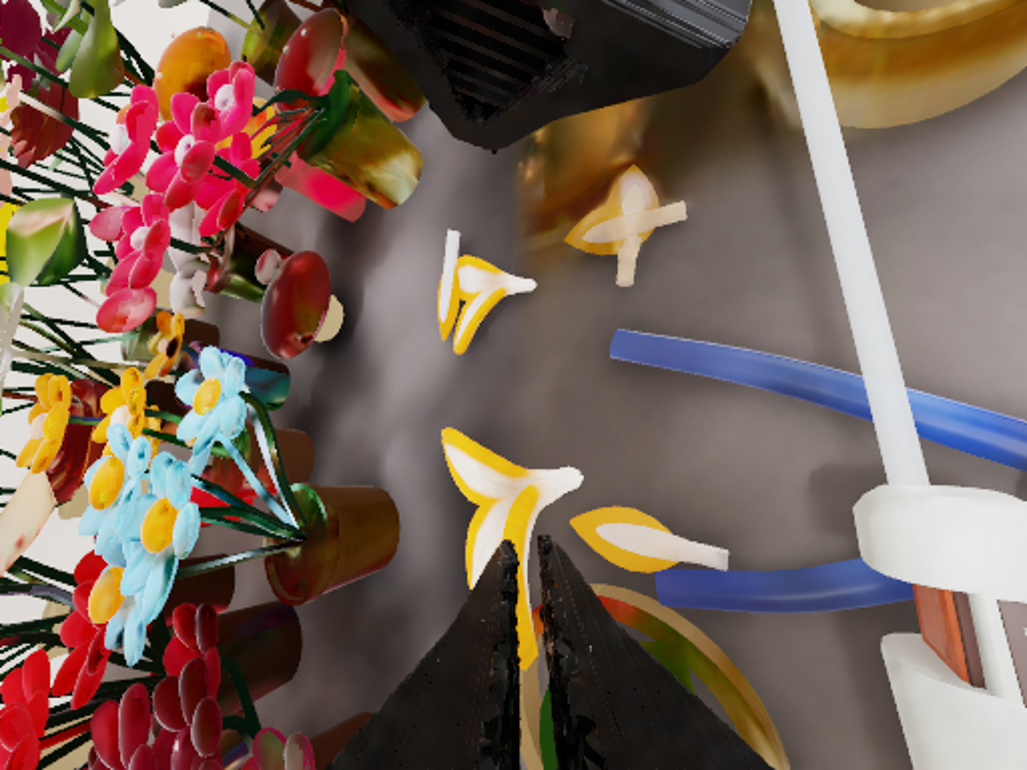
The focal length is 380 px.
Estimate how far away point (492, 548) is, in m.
0.106
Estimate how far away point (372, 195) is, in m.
0.237
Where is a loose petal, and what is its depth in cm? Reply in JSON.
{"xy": [450, 281], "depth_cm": 19.2}
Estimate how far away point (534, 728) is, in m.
0.139
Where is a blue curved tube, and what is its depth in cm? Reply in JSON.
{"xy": [797, 592], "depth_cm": 11.0}
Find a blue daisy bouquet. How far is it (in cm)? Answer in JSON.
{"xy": [305, 536], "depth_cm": 17.6}
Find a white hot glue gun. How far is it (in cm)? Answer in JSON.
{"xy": [971, 654], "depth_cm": 7.8}
